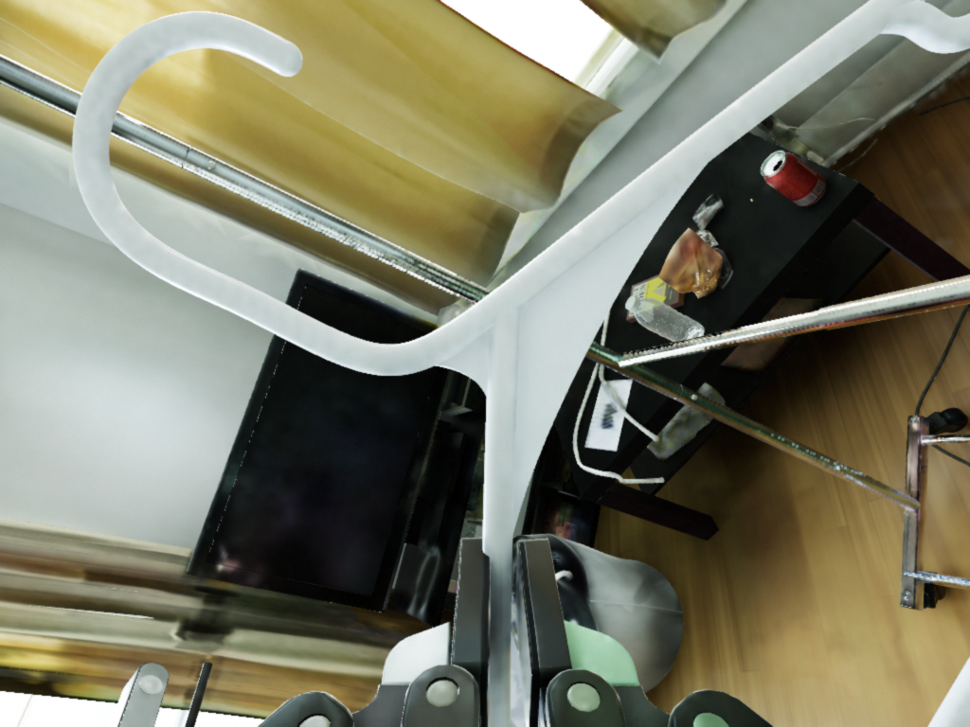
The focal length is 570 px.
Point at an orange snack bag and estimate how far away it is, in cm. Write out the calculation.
Location: (691, 261)
Edge pixels: (670, 250), (717, 283)
Size in the image = √((717 - 670)² + (283 - 250)²) = 57 px
True size ≈ 12.7 cm
Depth = focal length × true size / size in the image = 570 × 12.7 / 57 = 127.0 cm
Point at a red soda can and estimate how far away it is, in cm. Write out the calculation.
Location: (801, 178)
Edge pixels: (766, 158), (820, 198)
Size in the image = √((820 - 766)² + (198 - 158)²) = 67 px
True size ≈ 13.1 cm
Depth = focal length × true size / size in the image = 570 × 13.1 / 67 = 111.4 cm
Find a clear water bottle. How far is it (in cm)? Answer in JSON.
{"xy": [680, 326], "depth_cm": 124.6}
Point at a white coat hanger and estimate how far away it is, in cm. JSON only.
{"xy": [539, 354], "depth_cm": 12.3}
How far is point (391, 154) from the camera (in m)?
1.645
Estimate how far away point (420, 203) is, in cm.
168.9
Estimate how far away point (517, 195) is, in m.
1.616
